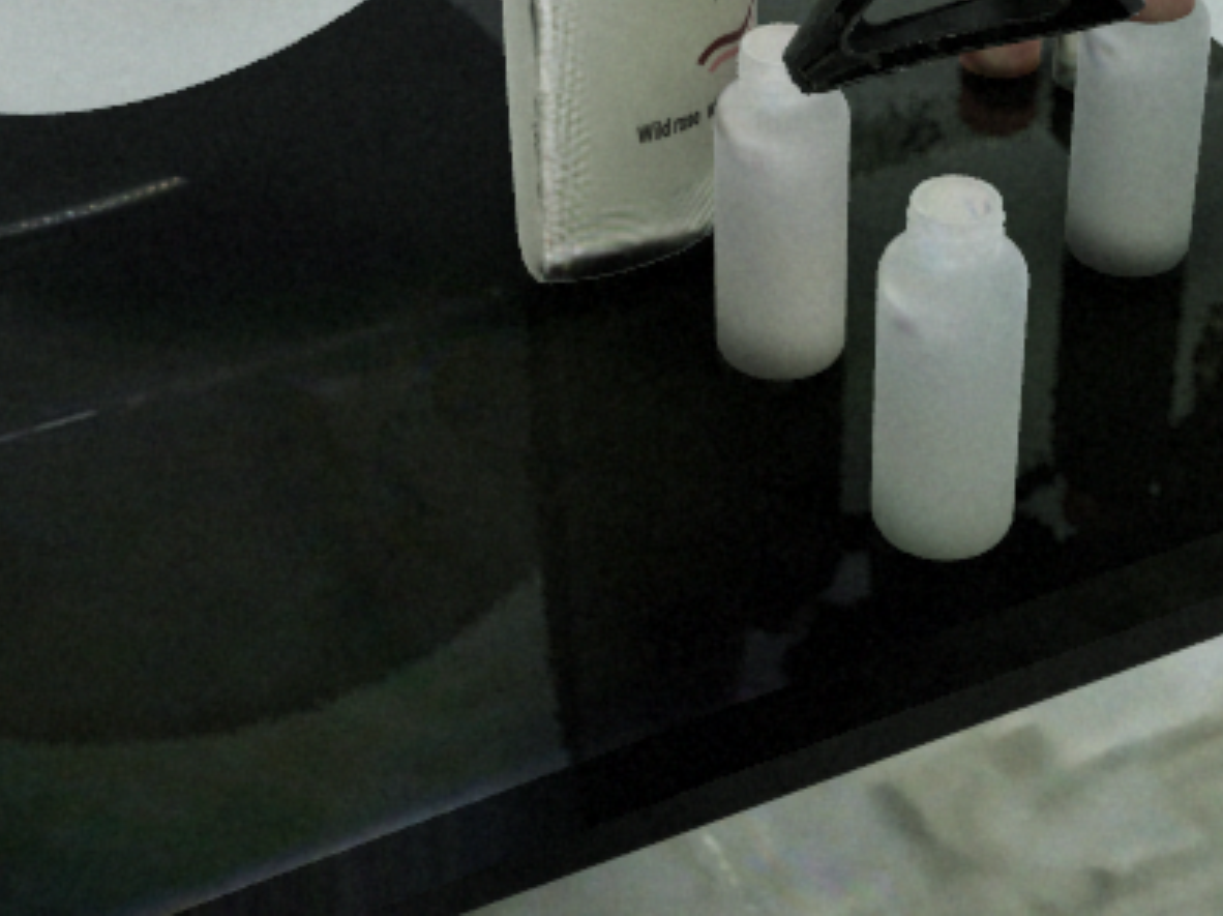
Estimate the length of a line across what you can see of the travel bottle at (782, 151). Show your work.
Real size ~ 8.9 cm
Edge pixels: (782, 25), (782, 378)
Size in pixels = 378 - 25 = 353 px
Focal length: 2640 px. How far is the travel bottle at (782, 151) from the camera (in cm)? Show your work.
Distance from the camera = focal length * real size / size in pixels = 2640 * 8.9 / 353 = 66.6 cm
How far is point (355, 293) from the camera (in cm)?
69.3
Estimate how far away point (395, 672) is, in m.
0.572
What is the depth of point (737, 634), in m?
0.579
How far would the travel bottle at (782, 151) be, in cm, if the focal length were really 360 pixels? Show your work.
Distance from the camera = focal length * real size / size in pixels = 360 * 8.9 / 353 = 9.1 cm
